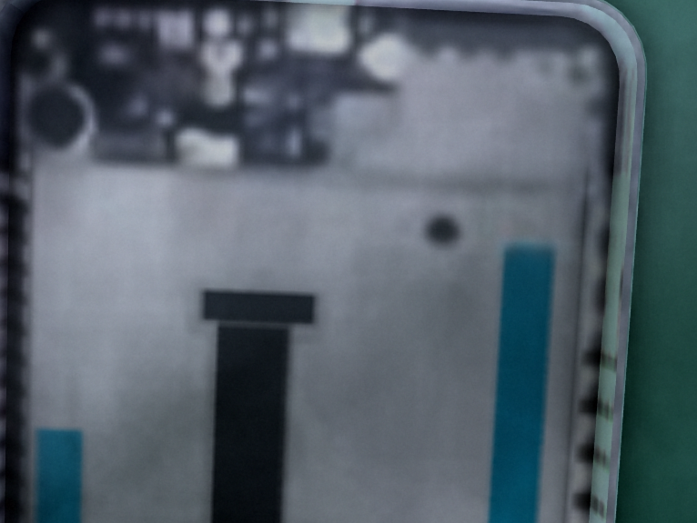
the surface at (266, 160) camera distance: 0.102 m.
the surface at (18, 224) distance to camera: 0.101 m.
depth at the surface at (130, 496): 0.104 m.
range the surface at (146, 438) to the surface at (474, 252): 0.046 m.
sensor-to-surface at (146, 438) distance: 0.104 m.
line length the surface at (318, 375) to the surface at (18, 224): 0.040 m.
